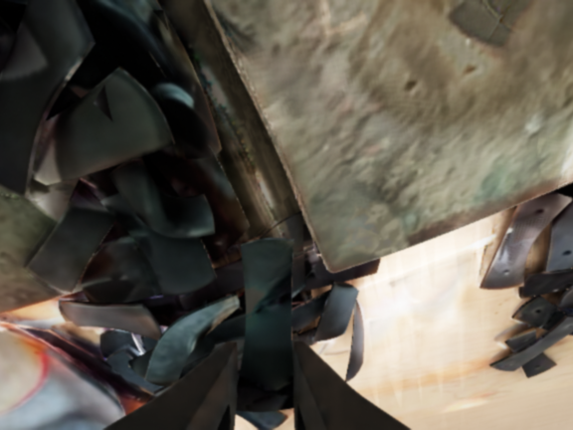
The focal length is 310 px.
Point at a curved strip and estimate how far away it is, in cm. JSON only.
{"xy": [168, 349], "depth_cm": 12.6}
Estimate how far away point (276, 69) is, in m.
0.08
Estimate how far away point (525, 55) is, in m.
0.08
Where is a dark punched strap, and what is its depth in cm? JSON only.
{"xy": [565, 326], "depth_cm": 17.2}
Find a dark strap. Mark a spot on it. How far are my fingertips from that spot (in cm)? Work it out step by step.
Where the fingertips would meet: pixel (265, 362), depth ≈ 8.3 cm
Dark strap: pixel (268, 322), depth ≈ 7.4 cm
Forward = object depth - fingertip depth = 7.4 - 8.3 = -0.9 cm
Right of the fingertips ≈ 0.1 cm
Down from the fingertips ≈ -1.4 cm
Total distance = √(forward² + right² + down²) = √((-0.9)² + 0.1² + (-1.4)²) = 1.7 cm
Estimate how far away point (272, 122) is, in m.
0.09
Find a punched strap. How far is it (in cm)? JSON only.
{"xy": [509, 254], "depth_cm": 15.3}
